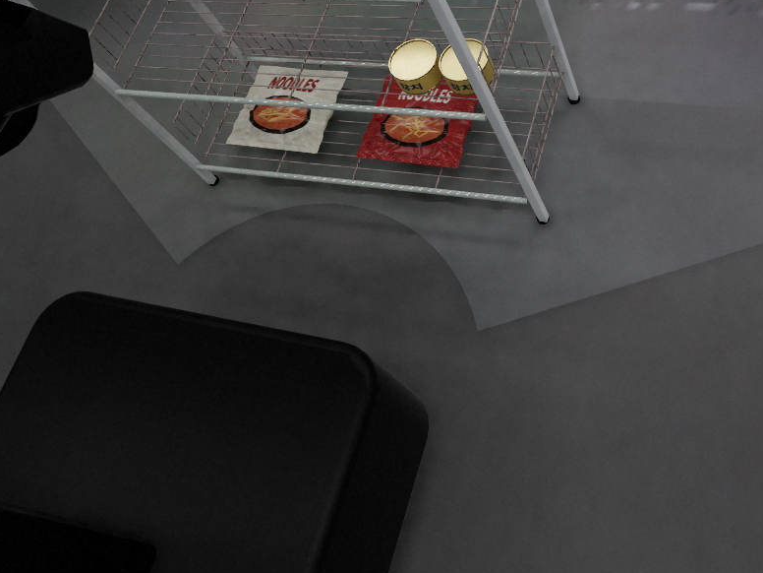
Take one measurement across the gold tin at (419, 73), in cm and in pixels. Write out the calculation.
Real size ≈ 8.5 cm
Edges: (404, 42), (429, 92)
Size in pixels = √((429 - 404)² + (92 - 42)²) = 56 px
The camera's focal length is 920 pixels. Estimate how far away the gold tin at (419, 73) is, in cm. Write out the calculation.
Distance from the camera = focal length × real size / size in pixels = 920 × 8.5 / 56 = 139.6 cm
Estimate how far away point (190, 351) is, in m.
1.273
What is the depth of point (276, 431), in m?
1.181
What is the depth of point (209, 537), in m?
1.136
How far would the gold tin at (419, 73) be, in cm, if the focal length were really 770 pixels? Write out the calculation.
Distance from the camera = focal length × real size / size in pixels = 770 × 8.5 / 56 = 116.9 cm
